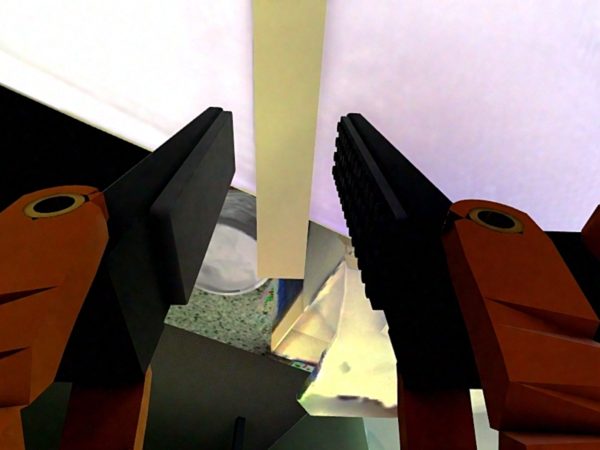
What's the as-the-crow-flies distance from the cream strip near (283,188) to point (15,141), in cm? Number only.
52.5

From the camera's point of view, is point (498,271) or the cream strip near (283,188) farther away?
cream strip near (283,188)

Tell me the distance from the camera to point (15,141). Measure in cm. Number only.
46.3

How far from the camera would you say point (277,207) is, in cm? Number only.
15.0

Need depth of point (262,214) from the camera. Measure in cm. Number only.
15.2

